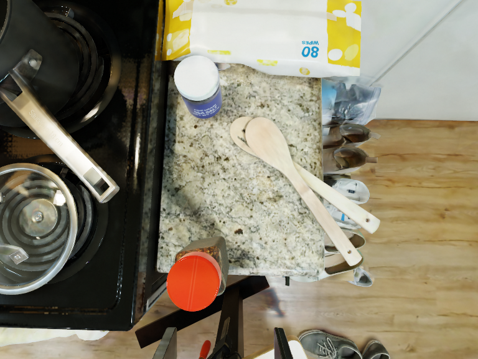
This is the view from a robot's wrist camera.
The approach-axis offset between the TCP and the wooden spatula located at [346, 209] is 0.22 m.
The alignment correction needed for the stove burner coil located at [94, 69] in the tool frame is 0.21 m to the left and 0.28 m up.
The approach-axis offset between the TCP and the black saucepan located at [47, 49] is 0.13 m.
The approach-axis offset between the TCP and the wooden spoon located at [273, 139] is 0.23 m.
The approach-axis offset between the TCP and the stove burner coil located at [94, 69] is 0.19 m.
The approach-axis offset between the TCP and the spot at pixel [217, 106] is 0.23 m.
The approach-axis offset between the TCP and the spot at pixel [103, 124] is 0.19 m.
